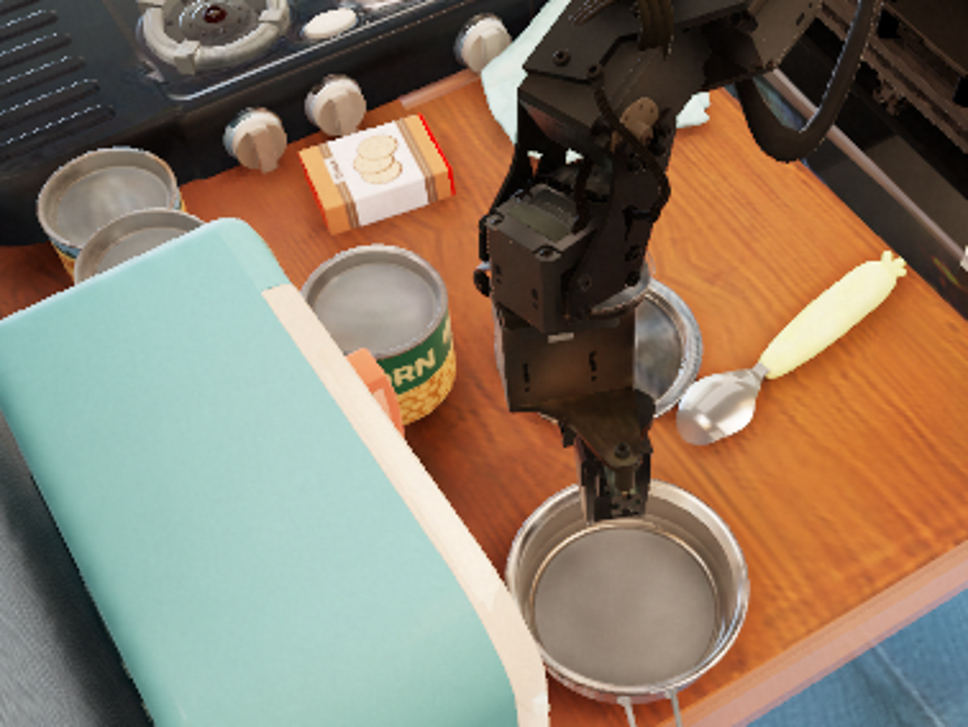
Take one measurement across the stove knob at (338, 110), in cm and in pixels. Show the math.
True size ~ 3.0 cm
Opposite edges: (329, 135), (349, 84)
Apparent size = sqrt((349 - 329)**2 + (135 - 84)**2) = 55 px
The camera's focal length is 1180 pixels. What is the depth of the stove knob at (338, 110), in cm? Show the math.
Distance from the camera = focal length * true size / apparent size = 1180 * 3.0 / 55 = 64.4 cm
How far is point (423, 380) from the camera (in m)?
0.54
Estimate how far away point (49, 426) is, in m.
0.38
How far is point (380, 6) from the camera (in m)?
0.67
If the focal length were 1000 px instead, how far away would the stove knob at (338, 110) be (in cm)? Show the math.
Distance from the camera = focal length * true size / apparent size = 1000 * 3.0 / 55 = 54.5 cm
